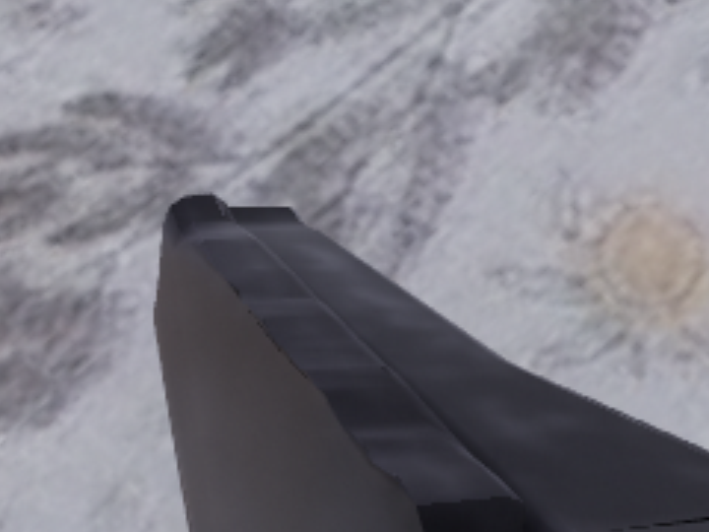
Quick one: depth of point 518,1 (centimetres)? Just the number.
24.0
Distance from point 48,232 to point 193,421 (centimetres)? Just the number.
8.9
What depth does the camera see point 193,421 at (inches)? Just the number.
5.6
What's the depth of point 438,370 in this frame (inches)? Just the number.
4.4
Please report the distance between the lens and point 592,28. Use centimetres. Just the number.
24.0
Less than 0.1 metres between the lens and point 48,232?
no
